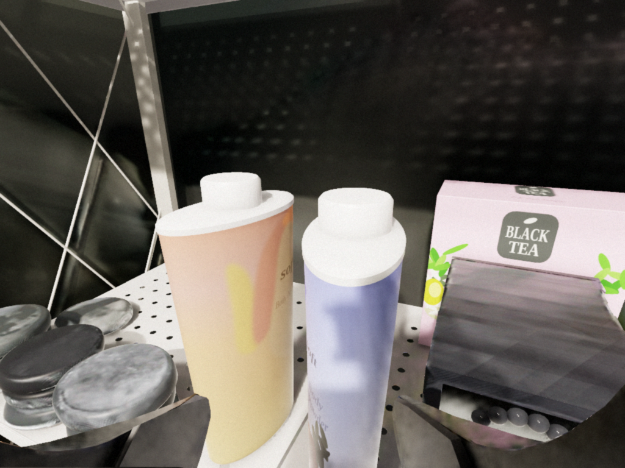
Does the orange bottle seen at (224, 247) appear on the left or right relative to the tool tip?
left

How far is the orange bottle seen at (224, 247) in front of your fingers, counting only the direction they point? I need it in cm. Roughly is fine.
9 centimetres

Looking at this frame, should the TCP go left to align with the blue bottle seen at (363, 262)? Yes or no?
no

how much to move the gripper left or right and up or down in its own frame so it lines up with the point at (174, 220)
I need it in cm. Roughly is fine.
left: 7 centimetres / up: 3 centimetres

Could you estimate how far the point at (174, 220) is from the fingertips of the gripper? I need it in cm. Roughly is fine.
12 centimetres

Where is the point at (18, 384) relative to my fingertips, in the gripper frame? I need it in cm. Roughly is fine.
left: 23 centimetres / down: 12 centimetres / forward: 11 centimetres

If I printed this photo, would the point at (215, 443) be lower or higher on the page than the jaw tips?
lower

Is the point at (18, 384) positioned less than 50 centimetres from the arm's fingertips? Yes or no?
yes

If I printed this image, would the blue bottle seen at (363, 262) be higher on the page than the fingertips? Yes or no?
yes

